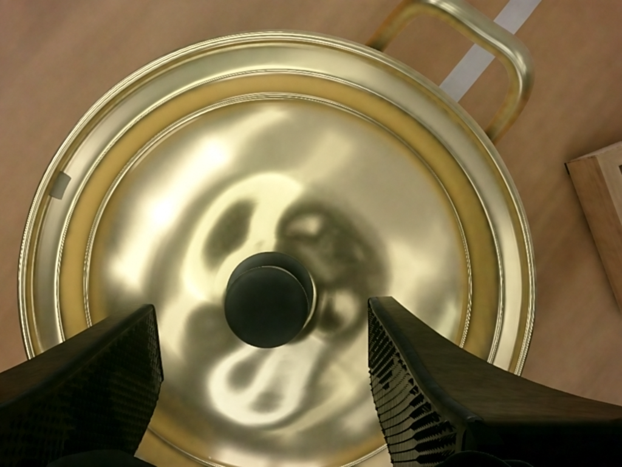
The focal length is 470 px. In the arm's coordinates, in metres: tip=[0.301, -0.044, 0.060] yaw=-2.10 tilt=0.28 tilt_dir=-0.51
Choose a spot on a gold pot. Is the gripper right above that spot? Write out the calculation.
Gold pot: pixel (410, 11)
Spot straight below the gripper: (270, 325)
Offset right in the image ≈ 0.043 m
Offset up in the image ≈ 0.090 m
Image right, in the arm's axes = (cos(yaw), sin(yaw)) = (cos(-2.10), sin(-2.10)) = (-0.505, -0.863)
Image up, in the arm's axes = (-sin(yaw), cos(yaw)) = (0.863, -0.505)
Move = offset right × image right + offset up × image up = 0.043 × (-0.505, -0.863) + 0.090 × (0.863, -0.505) = (0.056, -0.083) m
Goal = tip + move = (0.301, -0.044) + (0.056, -0.083) = (0.357, -0.127) m
Length of the move = √(0.056² + (-0.083)²) = 0.100 m
Lined up (within 0.02 m)? 0.100 ≥ 0.02, so no
